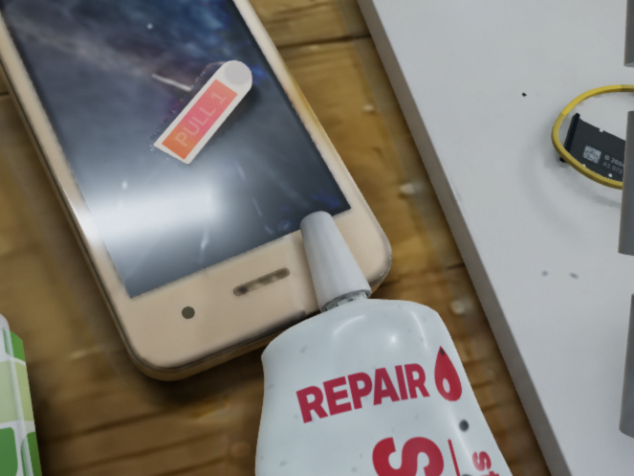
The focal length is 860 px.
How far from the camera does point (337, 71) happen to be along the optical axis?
24.5 cm

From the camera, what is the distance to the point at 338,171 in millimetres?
213

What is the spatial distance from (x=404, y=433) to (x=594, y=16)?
151mm

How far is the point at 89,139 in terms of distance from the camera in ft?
0.659

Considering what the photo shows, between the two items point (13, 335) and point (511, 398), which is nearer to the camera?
point (13, 335)

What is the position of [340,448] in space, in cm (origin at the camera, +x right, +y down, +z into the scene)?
(0.5, 4.0, 16.6)

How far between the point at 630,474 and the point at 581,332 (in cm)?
3.3

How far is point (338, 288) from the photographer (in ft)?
0.612

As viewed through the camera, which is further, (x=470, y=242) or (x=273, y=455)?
(x=470, y=242)

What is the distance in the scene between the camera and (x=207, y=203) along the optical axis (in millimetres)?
201

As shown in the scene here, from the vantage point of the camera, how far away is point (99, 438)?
18.6 cm

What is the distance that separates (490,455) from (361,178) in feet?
0.270

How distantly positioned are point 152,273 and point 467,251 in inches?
3.14

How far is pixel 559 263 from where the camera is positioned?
0.217m

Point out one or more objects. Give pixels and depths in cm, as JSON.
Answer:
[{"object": "yellow rubber band", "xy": [633, 89], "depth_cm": 24.6}]

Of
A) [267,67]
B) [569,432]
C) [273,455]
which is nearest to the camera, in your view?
[273,455]

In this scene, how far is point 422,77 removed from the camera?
9.28 inches

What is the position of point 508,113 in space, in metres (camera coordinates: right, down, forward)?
(0.052, -0.034, 0.236)
